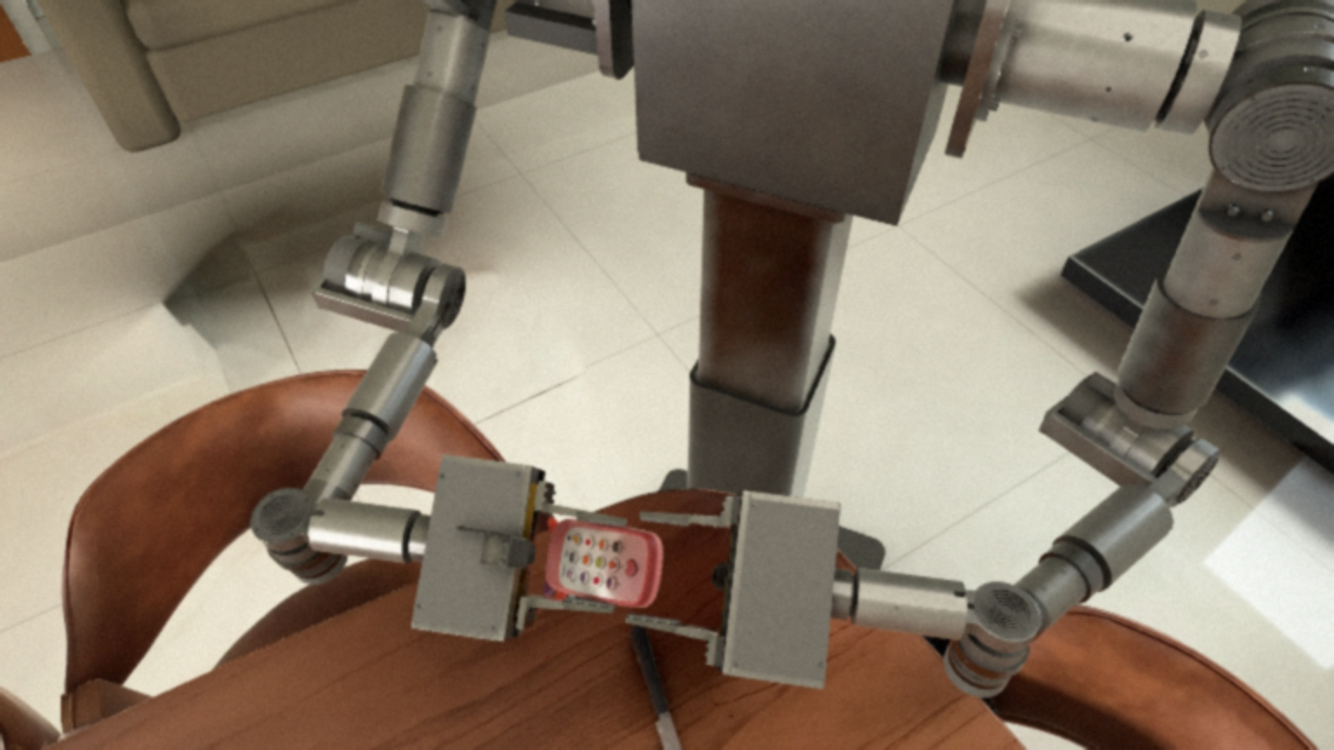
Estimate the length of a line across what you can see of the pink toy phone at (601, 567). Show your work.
True size ≈ 6.6 cm
Edge pixels: (598, 600), (607, 524)
Size in the image = √((607 − 598)² + (600 − 524)²) = 77 px
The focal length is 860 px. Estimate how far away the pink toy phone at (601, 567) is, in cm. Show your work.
Distance = focal length × true size / size in the image = 860 × 6.6 / 77 = 73.7 cm
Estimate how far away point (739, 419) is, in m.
1.126
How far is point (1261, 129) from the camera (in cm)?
63.2
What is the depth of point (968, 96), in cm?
69.6
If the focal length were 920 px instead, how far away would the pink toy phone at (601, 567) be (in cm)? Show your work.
Distance = focal length × true size / size in the image = 920 × 6.6 / 77 = 78.9 cm
